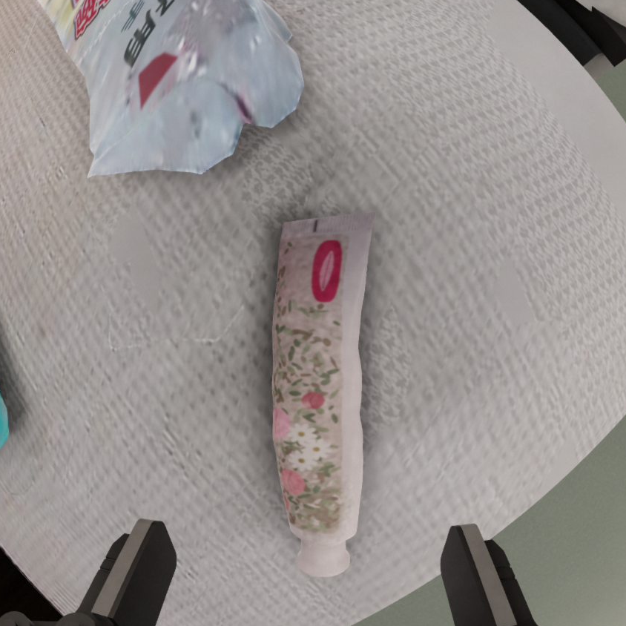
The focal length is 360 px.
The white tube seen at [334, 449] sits 164 mm from the camera.
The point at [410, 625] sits 859 mm from the camera.
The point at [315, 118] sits 186 mm from the camera.
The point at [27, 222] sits 194 mm from the camera.
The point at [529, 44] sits 179 mm from the camera.
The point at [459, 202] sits 184 mm from the camera.
